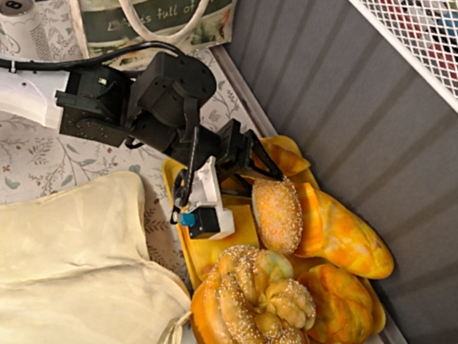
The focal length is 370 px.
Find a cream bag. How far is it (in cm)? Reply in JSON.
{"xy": [82, 282], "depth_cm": 42.5}
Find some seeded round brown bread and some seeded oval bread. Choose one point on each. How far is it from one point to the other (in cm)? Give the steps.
Seeded round brown bread: pixel (245, 293), depth ≈ 36.8 cm
Seeded oval bread: pixel (285, 226), depth ≈ 44.6 cm
Gap across the image ≈ 7.9 cm
Depth gap = 44.6 - 36.8 = 7.8 cm
Distance = sqrt(gap across the image^2 + depth gap^2) = sqrt(7.9^2 + 7.8^2) = 11.1 cm
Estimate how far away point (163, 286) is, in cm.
43.6
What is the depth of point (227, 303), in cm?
35.4
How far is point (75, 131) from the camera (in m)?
0.418
